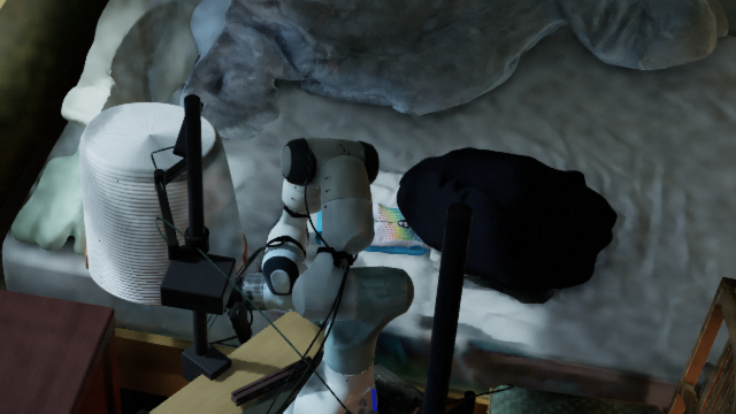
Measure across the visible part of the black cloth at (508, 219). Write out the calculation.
Physical size ≈ 55.6 cm
Edges: (400, 187), (603, 248)
Size in pixels = sqrt((603 - 400)^2 + (248 - 187)^2) = 212 px
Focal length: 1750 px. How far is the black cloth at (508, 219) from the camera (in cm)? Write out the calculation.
Depth = focal length * physical size / size in pixels = 1750 * 55.6 / 212 = 459.0 cm
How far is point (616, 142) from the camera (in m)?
4.857
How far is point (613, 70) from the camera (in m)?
5.102
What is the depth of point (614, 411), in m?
4.142
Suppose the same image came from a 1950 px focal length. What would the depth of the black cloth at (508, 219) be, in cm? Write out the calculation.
Depth = focal length * physical size / size in pixels = 1950 * 55.6 / 212 = 511.4 cm
